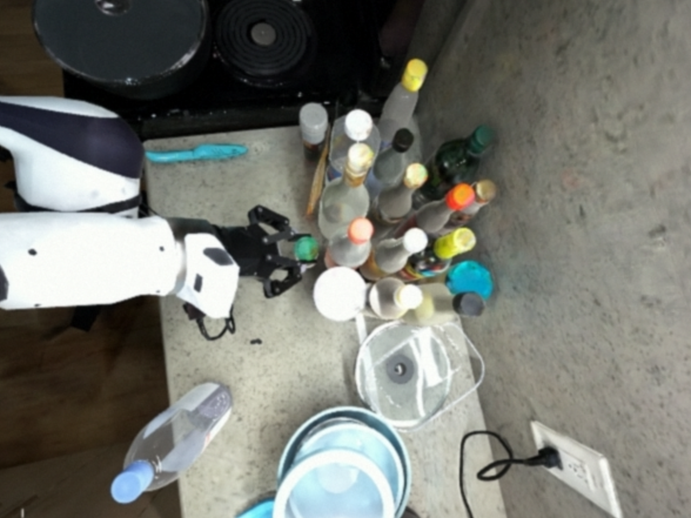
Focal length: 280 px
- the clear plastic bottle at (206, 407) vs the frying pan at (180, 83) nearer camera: The clear plastic bottle
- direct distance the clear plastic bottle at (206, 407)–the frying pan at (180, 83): 56 cm
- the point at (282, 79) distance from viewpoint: 59 cm
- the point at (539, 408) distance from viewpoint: 42 cm
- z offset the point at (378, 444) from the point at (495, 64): 9 cm
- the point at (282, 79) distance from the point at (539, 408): 75 cm
